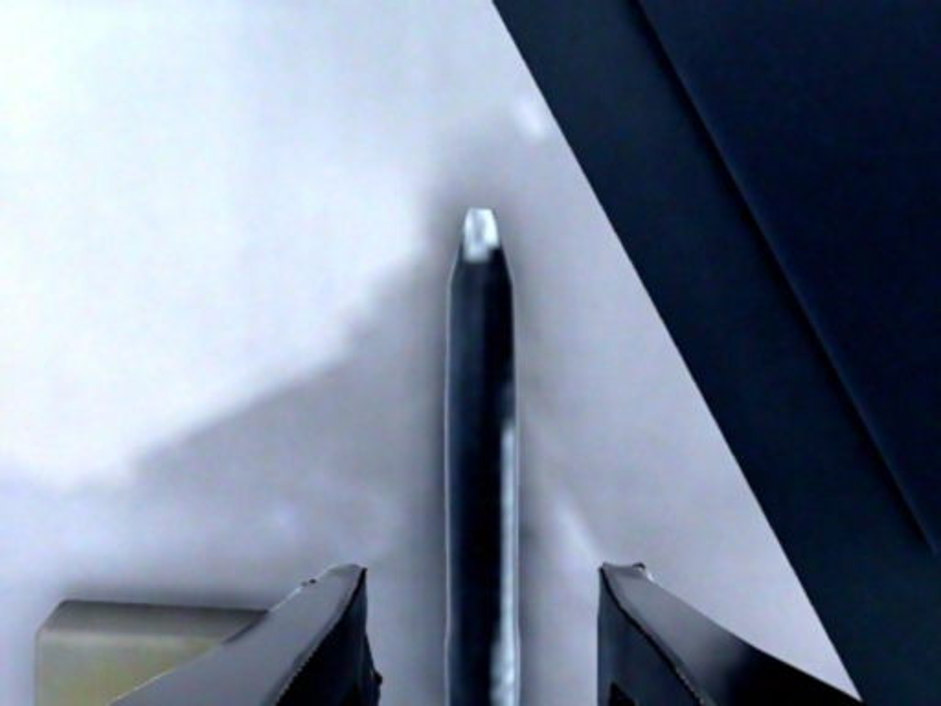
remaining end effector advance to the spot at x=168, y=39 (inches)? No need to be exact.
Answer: 1 inch
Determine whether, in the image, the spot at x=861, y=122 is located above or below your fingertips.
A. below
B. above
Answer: B.
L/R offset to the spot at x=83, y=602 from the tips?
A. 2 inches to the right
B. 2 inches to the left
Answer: B.
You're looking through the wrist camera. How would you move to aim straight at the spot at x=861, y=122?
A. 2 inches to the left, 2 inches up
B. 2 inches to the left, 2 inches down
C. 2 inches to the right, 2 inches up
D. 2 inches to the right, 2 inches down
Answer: C.
